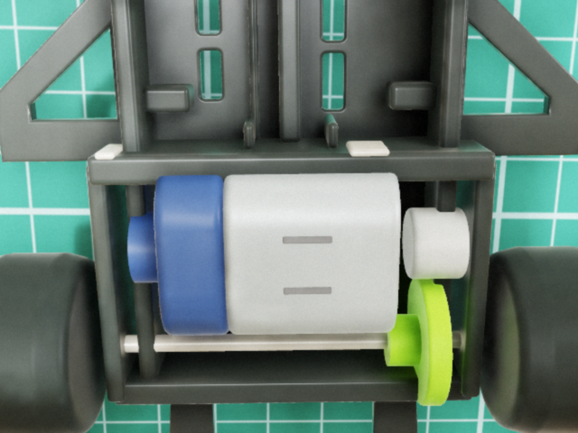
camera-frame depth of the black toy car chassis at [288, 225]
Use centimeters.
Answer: 7.3
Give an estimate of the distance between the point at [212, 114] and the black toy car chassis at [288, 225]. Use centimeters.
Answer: 2.0
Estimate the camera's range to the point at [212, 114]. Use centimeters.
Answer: 8.5
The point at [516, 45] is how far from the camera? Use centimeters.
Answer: 8.0
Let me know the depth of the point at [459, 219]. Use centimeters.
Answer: 7.9
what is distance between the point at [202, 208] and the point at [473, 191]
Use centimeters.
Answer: 3.1
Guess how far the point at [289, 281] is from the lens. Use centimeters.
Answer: 7.5
